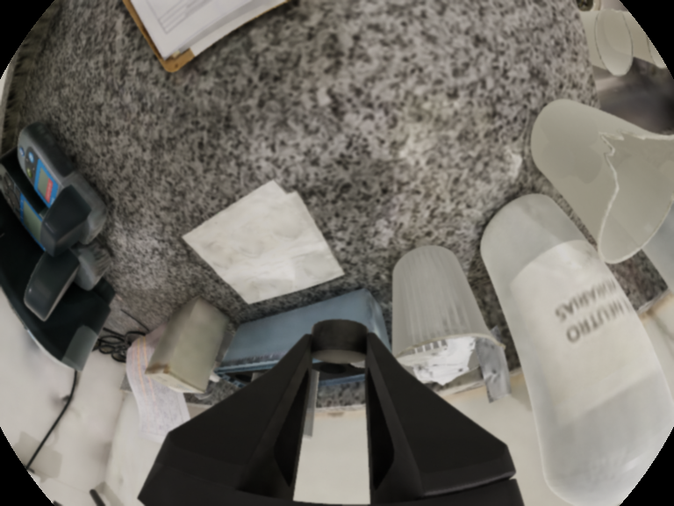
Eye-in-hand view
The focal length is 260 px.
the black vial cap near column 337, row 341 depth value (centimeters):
9.7
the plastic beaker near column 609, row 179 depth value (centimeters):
6.9
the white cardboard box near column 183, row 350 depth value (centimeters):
23.1
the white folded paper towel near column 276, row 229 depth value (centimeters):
20.3
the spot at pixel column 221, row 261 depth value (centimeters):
23.3
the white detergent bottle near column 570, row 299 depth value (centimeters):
9.8
